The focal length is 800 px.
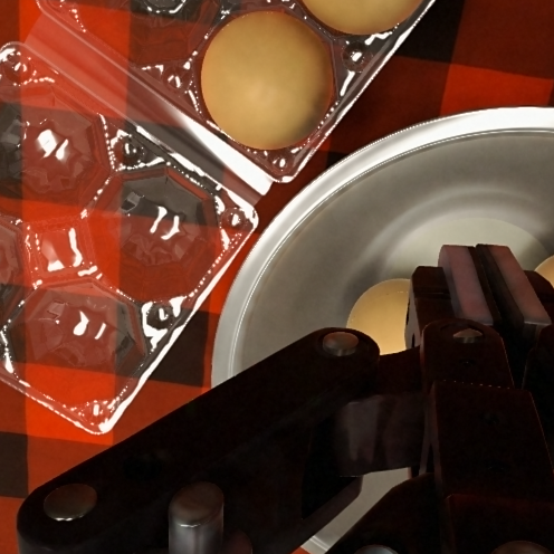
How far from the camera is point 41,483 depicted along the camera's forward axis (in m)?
0.40

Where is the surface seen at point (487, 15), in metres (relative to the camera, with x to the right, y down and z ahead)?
(0.077, -0.096, 0.291)

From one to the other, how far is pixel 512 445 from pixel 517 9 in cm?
23.9

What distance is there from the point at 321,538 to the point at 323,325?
85 millimetres

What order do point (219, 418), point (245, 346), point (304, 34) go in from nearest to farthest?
point (219, 418) → point (304, 34) → point (245, 346)

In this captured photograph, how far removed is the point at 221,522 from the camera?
0.284ft

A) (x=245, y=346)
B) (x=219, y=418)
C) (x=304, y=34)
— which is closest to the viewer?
(x=219, y=418)

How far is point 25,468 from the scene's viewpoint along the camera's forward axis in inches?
15.55

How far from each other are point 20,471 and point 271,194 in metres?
0.19

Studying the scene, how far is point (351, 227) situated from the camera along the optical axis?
1.030ft

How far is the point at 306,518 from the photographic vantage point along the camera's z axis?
11.4 centimetres

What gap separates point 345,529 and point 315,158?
0.15m

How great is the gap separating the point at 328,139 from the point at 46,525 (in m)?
0.25

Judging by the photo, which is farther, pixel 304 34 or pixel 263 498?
pixel 304 34

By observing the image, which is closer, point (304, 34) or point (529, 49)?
point (304, 34)

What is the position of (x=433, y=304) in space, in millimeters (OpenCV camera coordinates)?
(28, 5, 142)

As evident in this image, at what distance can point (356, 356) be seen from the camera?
11.4cm

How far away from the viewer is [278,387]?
0.349 ft

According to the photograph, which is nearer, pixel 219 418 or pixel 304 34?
pixel 219 418

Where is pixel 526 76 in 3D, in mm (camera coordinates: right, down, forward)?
(94, -76, 299)

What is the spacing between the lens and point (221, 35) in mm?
259

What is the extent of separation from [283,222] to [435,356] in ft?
0.46

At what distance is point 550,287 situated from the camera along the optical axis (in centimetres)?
14.8
